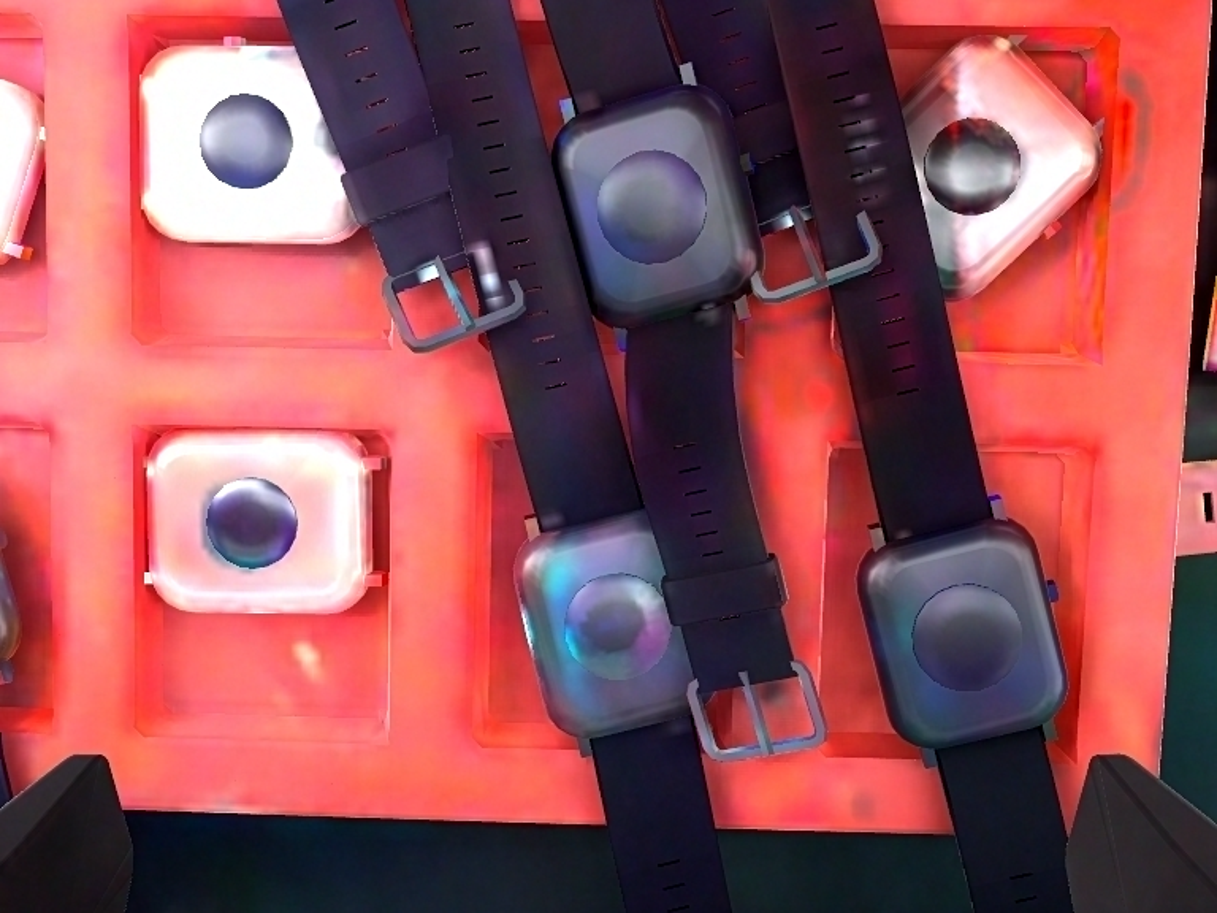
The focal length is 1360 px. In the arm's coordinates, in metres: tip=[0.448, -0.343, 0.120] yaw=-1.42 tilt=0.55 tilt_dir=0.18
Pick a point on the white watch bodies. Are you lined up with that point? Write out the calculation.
White watch bodies: pixel (273, 506)
Spot straight below the gripper: (615, 588)
Error right in the picture ≈ -0.069 m
Error up in the picture ≈ 0.016 m
Picture right, in the arm's axes = (cos(yaw), sin(yaw)) = (cos(-1.42), sin(-1.42)) = (0.150, -0.989)
Picture up, in the arm's axes = (-sin(yaw), cos(yaw)) = (0.989, 0.150)
Move = error right × picture right + error up × picture up = -0.069 × (0.150, -0.989) + 0.016 × (0.989, 0.150) = (0.005, 0.071) m
New position = tip + move = (0.448, -0.343) + (0.005, 0.071) = (0.453, -0.272) m
Distance to move = √(0.005² + 0.071²) = 0.071 m
Lined up (within 0.02 m)? 0.071 ≥ 0.02, so no
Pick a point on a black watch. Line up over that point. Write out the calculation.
Black watch: pixel (983, 590)
Spot straight below the gripper: (615, 588)
Error right in the picture ≈ 0.073 m
Error up in the picture ≈ 0.000 m
Picture right, in the arm's axes = (cos(yaw), sin(yaw)) = (cos(-1.42), sin(-1.42)) = (0.150, -0.989)
Picture up, in the arm's axes = (-sin(yaw), cos(yaw)) = (0.989, 0.150)
Move = error right × picture right + error up × picture up = 0.073 × (0.150, -0.989) + 0.000 × (0.989, 0.150) = (0.011, -0.072) m
New position = tip + move = (0.448, -0.343) + (0.011, -0.072) = (0.459, -0.415) m
Distance to move = √(0.011² + (-0.072)²) = 0.073 m
Lined up before moving (within 0.02 m)? 0.073 ≥ 0.02, so no
